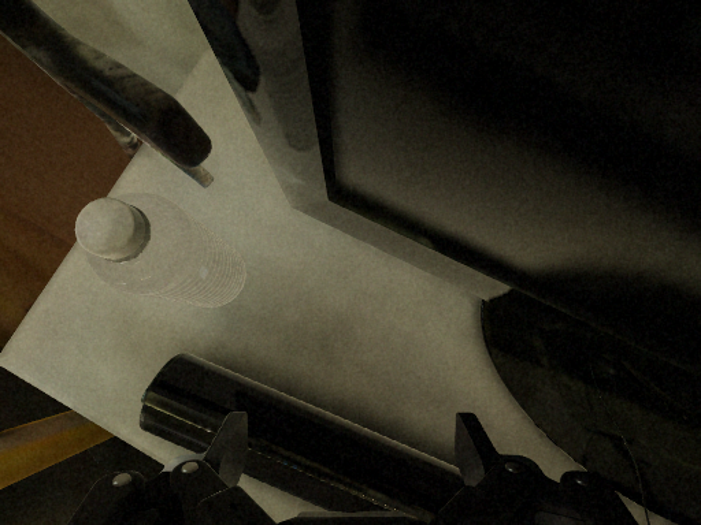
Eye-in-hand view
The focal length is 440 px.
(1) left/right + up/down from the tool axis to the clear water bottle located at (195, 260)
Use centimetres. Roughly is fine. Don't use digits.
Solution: left by nine centimetres, then up by six centimetres
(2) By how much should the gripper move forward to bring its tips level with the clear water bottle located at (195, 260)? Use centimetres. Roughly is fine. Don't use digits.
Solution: eight centimetres
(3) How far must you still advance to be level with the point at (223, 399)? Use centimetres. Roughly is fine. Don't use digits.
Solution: twelve centimetres
